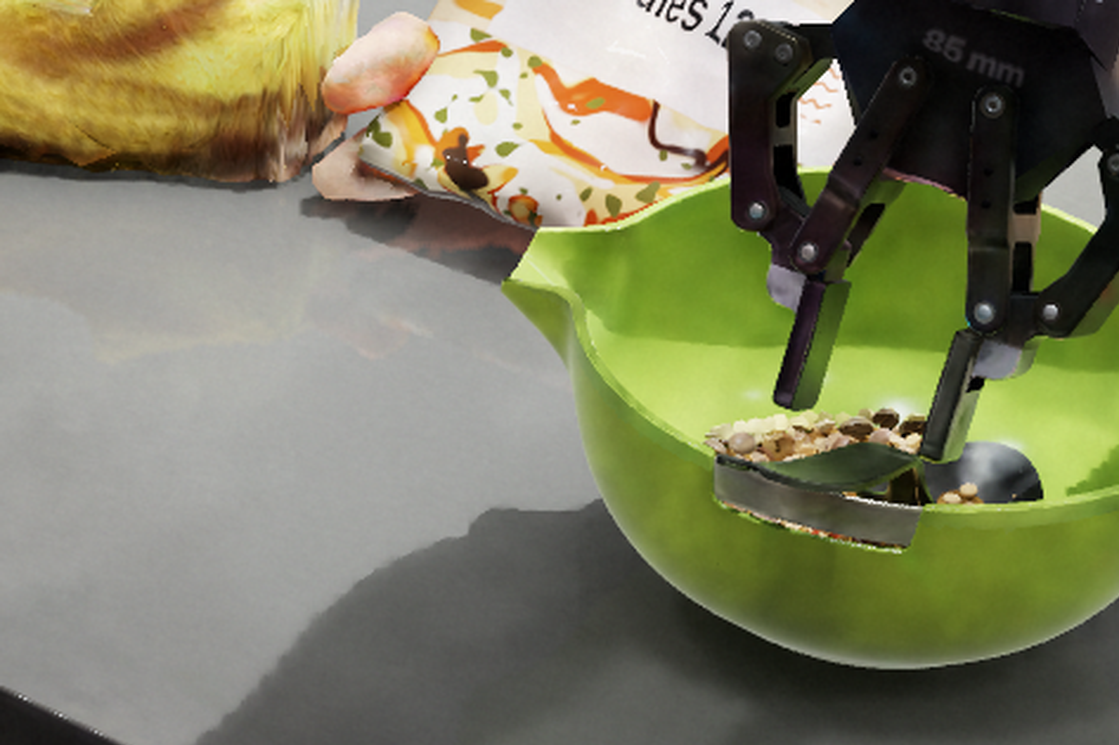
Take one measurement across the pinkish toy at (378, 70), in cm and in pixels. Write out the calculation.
Actual size: about 4.2 cm
Edge pixels: (332, 111), (430, 25)
Size in pixels = sqrt((430 - 332)^2 + (111 - 25)^2) = 130 px
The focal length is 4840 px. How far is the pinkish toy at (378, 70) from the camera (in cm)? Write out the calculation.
Depth = focal length * actual size / size in pixels = 4840 * 4.2 / 130 = 156.4 cm
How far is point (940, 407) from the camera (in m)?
1.335
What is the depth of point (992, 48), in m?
1.323
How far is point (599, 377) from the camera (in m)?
1.352
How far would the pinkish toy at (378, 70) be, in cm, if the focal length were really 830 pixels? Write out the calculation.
Depth = focal length * actual size / size in pixels = 830 * 4.2 / 130 = 26.8 cm
